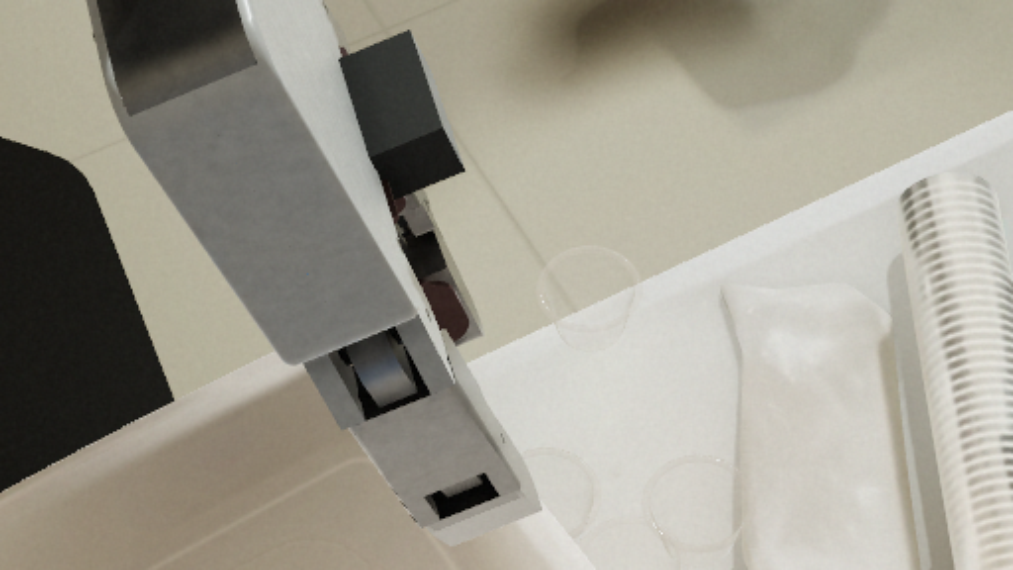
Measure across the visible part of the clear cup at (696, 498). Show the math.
True size: about 4.6 cm
Edges: (665, 463), (737, 542)
Size in the image = sqrt((737 - 665)^2 + (542 - 463)^2) = 107 px
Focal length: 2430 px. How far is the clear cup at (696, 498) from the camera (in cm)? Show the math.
Distance = focal length * true size / size in the image = 2430 * 4.6 / 107 = 104.5 cm
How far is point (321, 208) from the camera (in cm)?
61.5
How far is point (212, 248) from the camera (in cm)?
61.6
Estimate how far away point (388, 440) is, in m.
0.72
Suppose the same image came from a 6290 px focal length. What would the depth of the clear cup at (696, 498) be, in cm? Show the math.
Distance = focal length * true size / size in the image = 6290 * 4.6 / 107 = 270.4 cm
